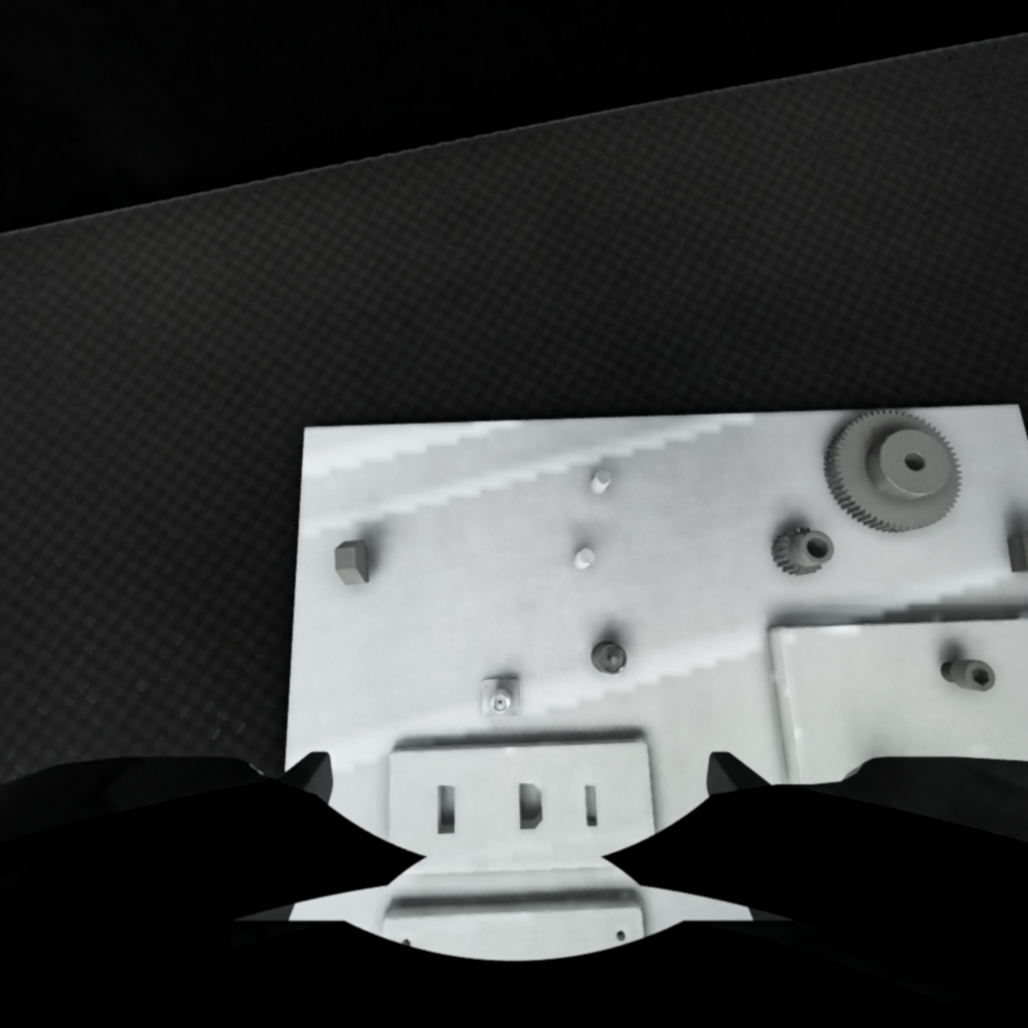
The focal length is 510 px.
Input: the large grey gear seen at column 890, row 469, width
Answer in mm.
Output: About 63 mm
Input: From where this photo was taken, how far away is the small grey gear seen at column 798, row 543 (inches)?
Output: About 9.3 in
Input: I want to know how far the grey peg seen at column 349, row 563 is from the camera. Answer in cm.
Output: About 22.9 cm
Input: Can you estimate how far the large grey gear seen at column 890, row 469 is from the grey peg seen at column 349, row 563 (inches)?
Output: About 10.2 in
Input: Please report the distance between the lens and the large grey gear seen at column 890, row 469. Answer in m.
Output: About 0.243 m
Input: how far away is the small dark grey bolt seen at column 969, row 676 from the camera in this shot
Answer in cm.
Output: About 21.6 cm
